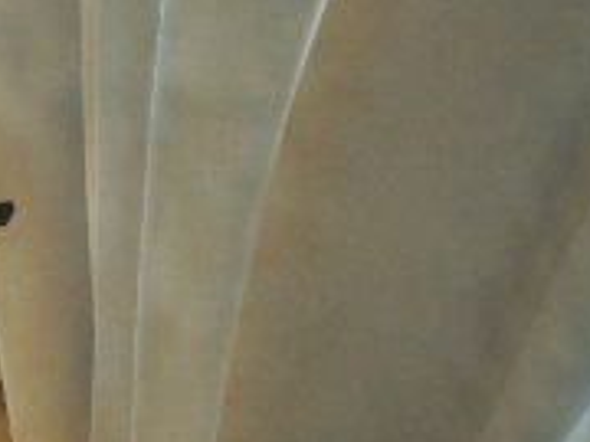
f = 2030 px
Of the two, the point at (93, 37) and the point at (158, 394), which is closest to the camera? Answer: The point at (93, 37).
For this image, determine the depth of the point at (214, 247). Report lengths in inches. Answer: 39.2 inches.
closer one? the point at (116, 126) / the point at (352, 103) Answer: The point at (352, 103).
